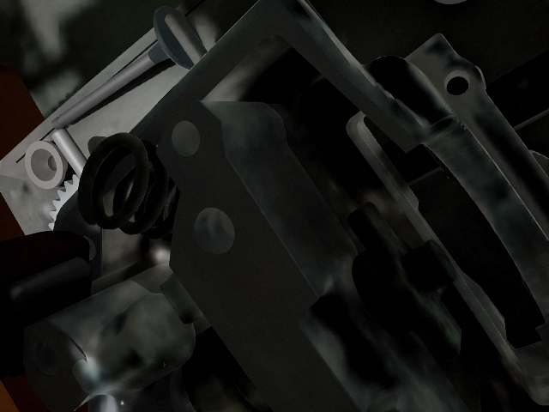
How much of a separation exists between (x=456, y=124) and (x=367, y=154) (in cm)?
3.8

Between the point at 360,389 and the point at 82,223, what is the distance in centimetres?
8.5

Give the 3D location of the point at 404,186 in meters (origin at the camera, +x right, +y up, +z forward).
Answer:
(0.043, 0.006, 0.157)

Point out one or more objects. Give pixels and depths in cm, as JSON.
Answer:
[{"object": "engine valve", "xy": [163, 33], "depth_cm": 16.2}, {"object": "dark valve spring", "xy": [140, 173], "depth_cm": 10.5}]

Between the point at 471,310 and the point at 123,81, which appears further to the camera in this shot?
the point at 123,81

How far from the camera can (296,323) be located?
0.080m

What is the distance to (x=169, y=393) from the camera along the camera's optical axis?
0.115 metres

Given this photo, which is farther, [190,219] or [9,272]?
[9,272]

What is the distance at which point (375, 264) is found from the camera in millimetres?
91

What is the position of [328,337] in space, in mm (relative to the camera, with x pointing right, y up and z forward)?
(10, -23, 84)

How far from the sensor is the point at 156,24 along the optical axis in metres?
0.161

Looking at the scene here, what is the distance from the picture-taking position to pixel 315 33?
9.6 centimetres

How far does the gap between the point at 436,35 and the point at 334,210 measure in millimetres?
63

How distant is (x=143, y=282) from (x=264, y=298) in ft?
0.190

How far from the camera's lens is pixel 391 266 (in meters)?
0.088

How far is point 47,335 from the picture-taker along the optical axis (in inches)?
4.03

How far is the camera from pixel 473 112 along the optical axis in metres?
0.131

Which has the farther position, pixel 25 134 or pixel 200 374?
pixel 25 134
